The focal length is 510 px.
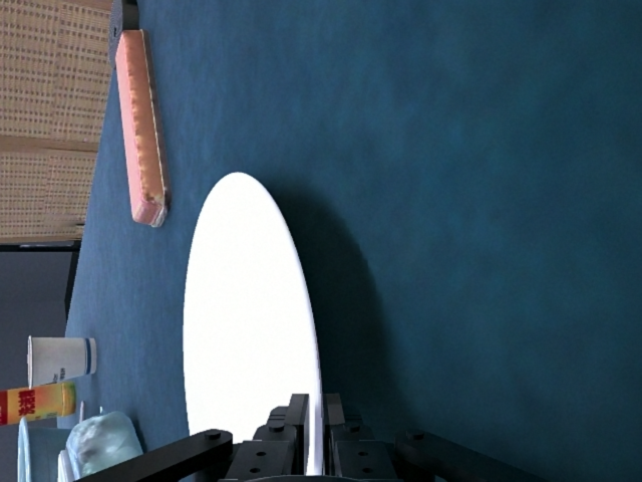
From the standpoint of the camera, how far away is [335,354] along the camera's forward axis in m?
0.230

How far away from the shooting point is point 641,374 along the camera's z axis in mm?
121

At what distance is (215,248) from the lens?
1.065ft

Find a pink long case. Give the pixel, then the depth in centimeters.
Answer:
[148,175], 44.1 centimeters

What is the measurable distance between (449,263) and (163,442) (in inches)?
15.18

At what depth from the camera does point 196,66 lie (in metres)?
0.390

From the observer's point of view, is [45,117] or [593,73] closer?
[593,73]

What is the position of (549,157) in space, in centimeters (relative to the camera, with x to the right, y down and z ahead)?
(6.4, -2.3, 14.2)

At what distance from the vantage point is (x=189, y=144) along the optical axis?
40.3cm

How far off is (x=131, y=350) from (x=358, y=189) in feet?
1.446

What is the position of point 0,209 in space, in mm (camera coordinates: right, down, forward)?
(-987, -97, 1568)

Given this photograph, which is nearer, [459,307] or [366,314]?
[459,307]

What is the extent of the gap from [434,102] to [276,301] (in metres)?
0.124

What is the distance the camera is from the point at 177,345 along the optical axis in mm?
427

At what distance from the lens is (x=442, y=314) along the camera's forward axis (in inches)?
6.90

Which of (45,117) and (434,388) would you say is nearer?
(434,388)

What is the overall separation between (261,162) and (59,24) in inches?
41.39

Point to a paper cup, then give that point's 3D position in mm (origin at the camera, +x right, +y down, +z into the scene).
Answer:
(72, 358), at (-357, 170, 733)

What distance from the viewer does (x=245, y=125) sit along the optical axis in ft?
1.029
